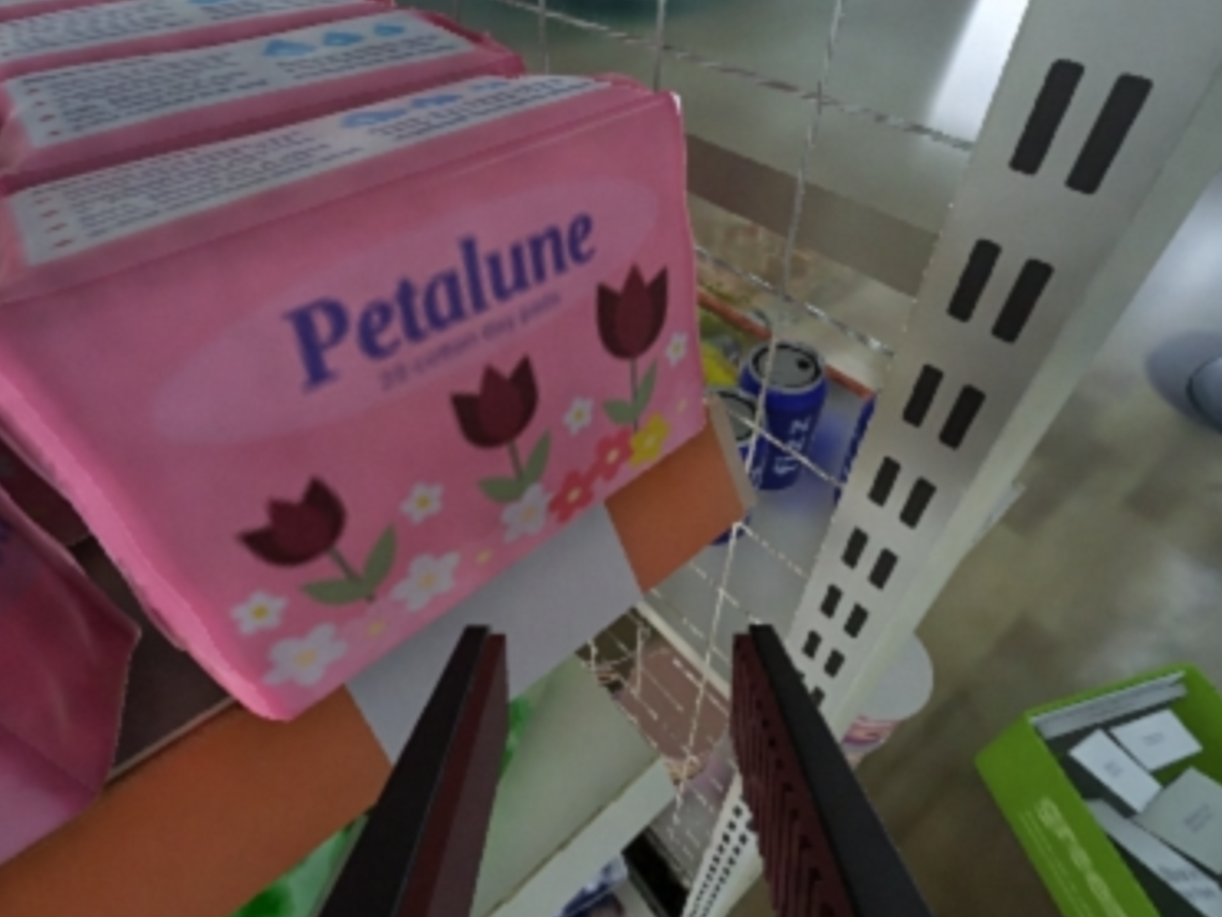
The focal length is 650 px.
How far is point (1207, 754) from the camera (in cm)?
93.9
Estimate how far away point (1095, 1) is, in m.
0.10
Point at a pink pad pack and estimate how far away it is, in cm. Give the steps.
Position in the image: (431, 369)
Edges: (70, 502), (652, 92)
Apparent size = √((652 - 70)² + (502 - 92)²) = 712 px
True size ≈ 12.4 cm
Depth = focal length × true size / apparent size = 650 × 12.4 / 712 = 11.3 cm
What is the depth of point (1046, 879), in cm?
89.6
